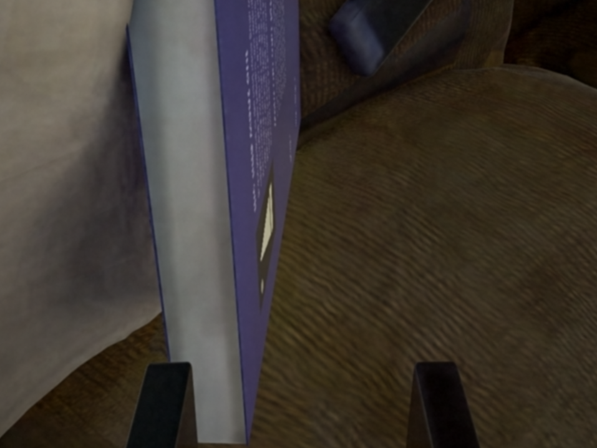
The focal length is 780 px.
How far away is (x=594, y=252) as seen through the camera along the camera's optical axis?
0.355 m

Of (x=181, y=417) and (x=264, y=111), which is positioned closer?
(x=181, y=417)

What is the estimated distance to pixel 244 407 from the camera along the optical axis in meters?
0.194

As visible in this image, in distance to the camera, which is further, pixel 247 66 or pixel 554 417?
pixel 554 417

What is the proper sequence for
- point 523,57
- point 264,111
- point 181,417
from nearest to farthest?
point 181,417 → point 264,111 → point 523,57

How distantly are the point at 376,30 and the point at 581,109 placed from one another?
12.9 cm

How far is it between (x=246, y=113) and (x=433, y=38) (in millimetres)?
294

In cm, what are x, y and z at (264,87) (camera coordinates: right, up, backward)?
(-1.0, 4.0, -22.9)

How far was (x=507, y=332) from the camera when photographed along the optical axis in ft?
1.024

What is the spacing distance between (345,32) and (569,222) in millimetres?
141

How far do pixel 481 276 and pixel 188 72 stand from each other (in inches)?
8.22

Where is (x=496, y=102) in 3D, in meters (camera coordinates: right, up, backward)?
(0.110, 0.067, -0.433)

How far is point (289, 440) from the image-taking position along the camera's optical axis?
28.4 centimetres

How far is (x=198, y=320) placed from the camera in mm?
182

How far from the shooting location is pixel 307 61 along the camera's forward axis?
391 millimetres

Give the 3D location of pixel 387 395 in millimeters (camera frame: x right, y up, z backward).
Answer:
(33, -64, -291)

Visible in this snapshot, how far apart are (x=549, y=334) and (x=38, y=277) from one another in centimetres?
20.1

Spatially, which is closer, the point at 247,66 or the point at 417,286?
the point at 247,66

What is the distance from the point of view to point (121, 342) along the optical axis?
12.97 inches

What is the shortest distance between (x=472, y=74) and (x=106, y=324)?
11.62 inches

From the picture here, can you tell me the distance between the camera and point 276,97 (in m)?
0.269

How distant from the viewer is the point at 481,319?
0.315m

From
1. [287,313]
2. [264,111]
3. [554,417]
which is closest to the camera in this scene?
[264,111]
